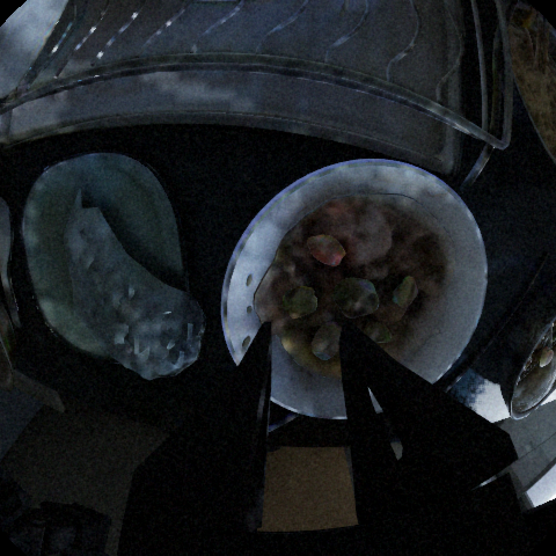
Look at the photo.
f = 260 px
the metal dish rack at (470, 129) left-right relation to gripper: right
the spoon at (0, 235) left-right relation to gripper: left
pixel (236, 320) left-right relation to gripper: left
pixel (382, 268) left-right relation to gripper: right
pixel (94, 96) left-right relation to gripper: left
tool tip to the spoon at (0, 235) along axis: 83 millimeters
